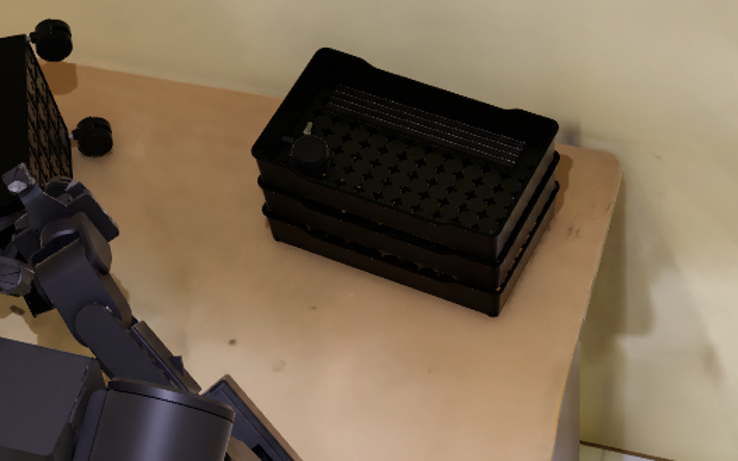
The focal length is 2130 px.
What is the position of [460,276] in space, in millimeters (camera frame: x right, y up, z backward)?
(109, -55, -2558)

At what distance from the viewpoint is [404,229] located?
8.321 feet

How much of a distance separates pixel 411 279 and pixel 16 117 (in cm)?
51.4

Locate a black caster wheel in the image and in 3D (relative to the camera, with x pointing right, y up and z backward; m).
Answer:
[310, 147], at (-0.071, 0.100, -2.581)

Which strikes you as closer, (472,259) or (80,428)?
(80,428)

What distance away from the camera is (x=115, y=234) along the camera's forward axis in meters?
2.369

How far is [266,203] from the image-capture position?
263.5 cm

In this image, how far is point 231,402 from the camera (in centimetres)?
225.1

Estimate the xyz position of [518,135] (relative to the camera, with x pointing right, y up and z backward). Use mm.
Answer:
(183, 116, -2598)

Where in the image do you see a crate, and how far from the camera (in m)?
[454,108], 2.620 m

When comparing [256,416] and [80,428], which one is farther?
[256,416]

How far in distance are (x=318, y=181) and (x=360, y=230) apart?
0.284 feet

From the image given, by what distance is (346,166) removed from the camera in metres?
2.604

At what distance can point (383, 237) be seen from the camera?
8.413ft

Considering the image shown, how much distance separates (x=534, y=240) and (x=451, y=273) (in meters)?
0.126

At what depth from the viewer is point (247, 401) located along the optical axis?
2285 mm

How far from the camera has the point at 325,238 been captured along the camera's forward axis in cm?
262.3

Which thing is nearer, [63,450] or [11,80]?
[63,450]

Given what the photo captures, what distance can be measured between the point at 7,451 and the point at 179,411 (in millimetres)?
157
